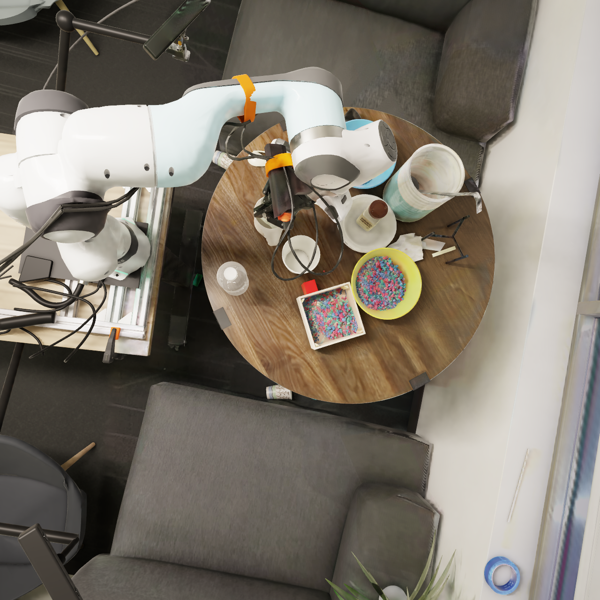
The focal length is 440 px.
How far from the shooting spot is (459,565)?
144.1 cm

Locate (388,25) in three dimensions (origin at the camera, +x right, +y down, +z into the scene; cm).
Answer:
(37.9, -117.6, 187.7)

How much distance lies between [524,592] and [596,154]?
4.535ft

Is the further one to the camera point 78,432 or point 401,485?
point 78,432

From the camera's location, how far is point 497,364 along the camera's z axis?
4.872 feet

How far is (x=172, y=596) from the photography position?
1.46 meters

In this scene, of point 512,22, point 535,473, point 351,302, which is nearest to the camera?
point 351,302

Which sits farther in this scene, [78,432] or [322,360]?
[78,432]

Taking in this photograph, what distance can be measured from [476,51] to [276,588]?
2.17 m

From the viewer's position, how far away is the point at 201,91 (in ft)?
2.04

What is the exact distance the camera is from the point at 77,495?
1.68 m

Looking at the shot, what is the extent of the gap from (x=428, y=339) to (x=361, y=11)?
5.025ft

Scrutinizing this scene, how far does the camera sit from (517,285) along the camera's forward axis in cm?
147.2

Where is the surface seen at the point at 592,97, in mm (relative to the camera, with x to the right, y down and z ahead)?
(957, -662, 1434)

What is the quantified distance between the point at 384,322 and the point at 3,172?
2.787 ft

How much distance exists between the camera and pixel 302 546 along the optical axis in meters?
1.69

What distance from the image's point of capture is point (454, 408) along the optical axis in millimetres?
1718
